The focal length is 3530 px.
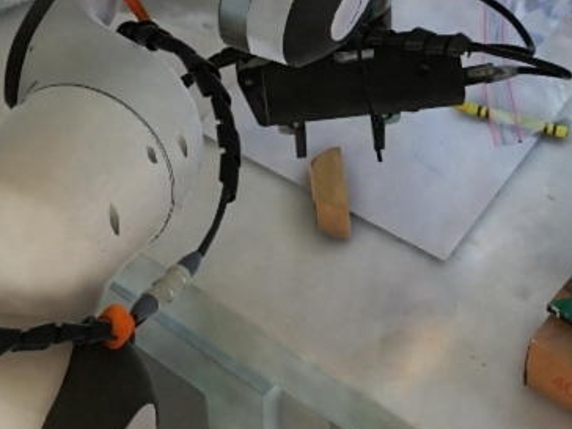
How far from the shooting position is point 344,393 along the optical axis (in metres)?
2.485

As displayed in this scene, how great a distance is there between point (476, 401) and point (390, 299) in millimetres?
105

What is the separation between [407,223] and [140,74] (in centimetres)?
56.4

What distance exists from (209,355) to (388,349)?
0.181 metres

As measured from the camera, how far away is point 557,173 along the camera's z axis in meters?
2.576

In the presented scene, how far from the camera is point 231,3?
2189 millimetres

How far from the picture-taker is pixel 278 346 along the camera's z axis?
8.205ft

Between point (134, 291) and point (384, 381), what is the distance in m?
0.223

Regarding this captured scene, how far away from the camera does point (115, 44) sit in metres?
2.049

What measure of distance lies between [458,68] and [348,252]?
27.1 centimetres

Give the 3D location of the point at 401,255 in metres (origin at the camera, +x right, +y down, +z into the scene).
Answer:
(0.083, 0.029, 2.536)

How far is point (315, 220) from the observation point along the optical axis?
8.381ft

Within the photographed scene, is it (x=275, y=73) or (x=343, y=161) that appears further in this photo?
(x=343, y=161)

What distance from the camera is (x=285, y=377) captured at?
252.8 centimetres

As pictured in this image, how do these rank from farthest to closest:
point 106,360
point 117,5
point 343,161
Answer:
point 343,161
point 117,5
point 106,360

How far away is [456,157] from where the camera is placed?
8.472 ft

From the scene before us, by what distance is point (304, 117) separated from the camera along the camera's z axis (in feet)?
7.559

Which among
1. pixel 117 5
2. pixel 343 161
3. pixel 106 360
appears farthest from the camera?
pixel 343 161

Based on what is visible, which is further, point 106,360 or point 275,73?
point 275,73

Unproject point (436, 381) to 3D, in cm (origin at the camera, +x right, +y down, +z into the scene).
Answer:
(10.5, 11.7, 247.4)

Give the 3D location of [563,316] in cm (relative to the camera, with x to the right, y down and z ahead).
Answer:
(19.2, 7.1, 243.7)

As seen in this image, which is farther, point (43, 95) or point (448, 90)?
point (448, 90)

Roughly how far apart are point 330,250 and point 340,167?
0.062 m
